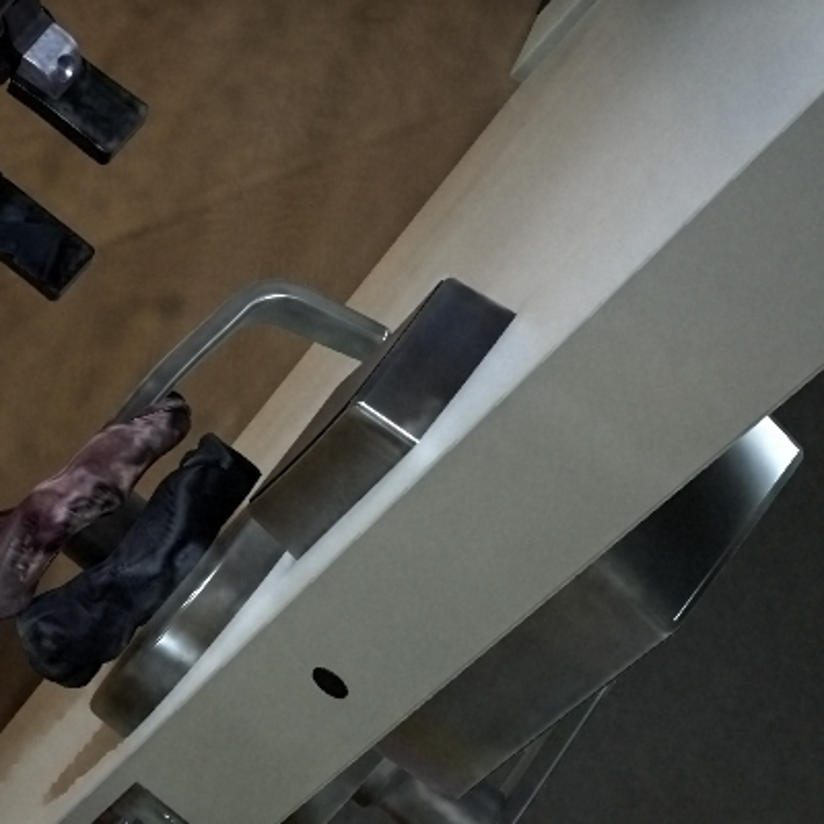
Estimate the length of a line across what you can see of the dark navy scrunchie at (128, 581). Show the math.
Actual span ≈ 8.9 cm
Edge pixels: (33, 668), (250, 461)
Apparent span = √((250 - 33)² + (668 - 461)²) = 300 px
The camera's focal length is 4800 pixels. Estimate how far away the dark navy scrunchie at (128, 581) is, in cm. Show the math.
Distance = focal length × actual span / apparent span = 4800 × 8.9 / 300 = 142.4 cm
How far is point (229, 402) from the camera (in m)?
2.545
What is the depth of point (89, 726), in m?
1.665
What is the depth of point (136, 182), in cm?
257.3
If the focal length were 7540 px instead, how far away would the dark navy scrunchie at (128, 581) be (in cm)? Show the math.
Distance = focal length × actual span / apparent span = 7540 × 8.9 / 300 = 223.7 cm
